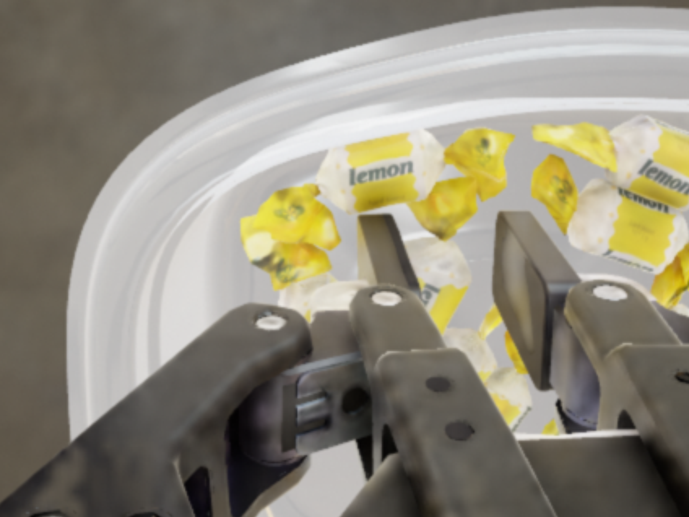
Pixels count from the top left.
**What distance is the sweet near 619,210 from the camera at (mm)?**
172 millimetres.

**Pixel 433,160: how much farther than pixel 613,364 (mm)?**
58 millimetres.

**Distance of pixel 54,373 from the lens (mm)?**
197 millimetres.

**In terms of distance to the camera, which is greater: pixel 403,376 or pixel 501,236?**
Pixel 501,236.

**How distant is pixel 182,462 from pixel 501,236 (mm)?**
93 millimetres.

